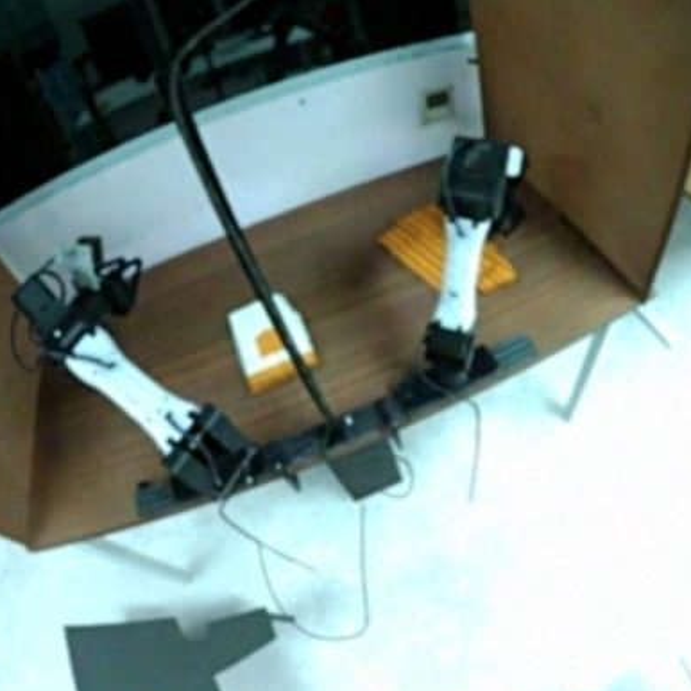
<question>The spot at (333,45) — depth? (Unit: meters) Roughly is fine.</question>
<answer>1.06 m</answer>
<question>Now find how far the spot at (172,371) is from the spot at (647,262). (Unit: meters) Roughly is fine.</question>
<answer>1.14 m</answer>
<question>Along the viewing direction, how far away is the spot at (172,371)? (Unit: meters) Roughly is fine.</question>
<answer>1.08 m</answer>
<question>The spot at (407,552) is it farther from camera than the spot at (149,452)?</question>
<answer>Yes</answer>
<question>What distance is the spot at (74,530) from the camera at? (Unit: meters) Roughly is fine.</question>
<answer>0.87 m</answer>
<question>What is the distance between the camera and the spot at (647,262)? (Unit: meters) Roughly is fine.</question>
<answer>0.84 m</answer>
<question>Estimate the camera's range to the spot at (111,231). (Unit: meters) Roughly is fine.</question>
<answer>1.21 m</answer>
